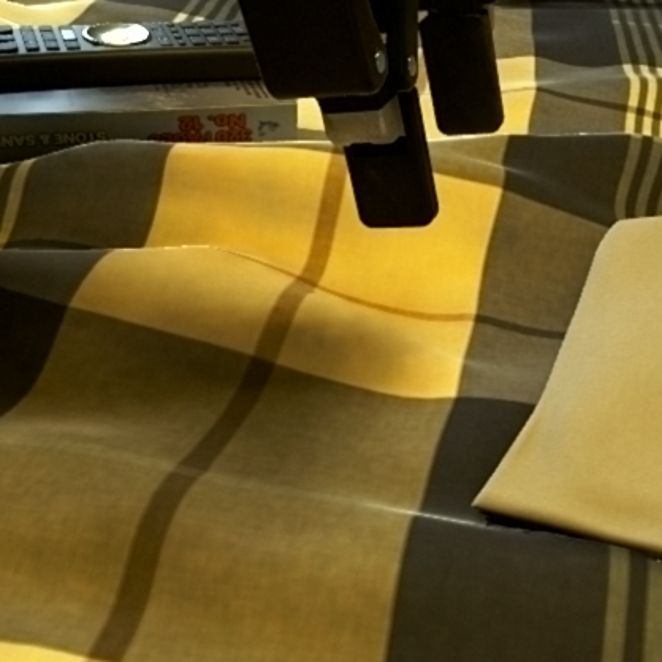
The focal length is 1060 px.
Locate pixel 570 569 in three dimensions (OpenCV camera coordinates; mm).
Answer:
(71, 71, 306)

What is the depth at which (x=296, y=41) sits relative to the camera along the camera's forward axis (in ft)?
0.781

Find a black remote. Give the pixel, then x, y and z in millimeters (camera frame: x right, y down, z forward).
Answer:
[116, 59], at (-108, -138, 556)

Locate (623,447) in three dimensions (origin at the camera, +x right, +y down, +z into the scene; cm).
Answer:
(9.7, 3.9, 34.1)

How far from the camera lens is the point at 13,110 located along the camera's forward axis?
535 millimetres

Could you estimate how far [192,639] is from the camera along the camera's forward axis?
0.308m

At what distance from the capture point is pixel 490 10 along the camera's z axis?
332mm

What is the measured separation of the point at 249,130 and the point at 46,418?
0.234m

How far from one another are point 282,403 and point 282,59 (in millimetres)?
183

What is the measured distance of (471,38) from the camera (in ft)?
1.064

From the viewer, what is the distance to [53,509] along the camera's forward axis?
33.6 cm

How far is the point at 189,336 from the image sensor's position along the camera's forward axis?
1.372 ft

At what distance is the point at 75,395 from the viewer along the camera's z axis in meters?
0.405
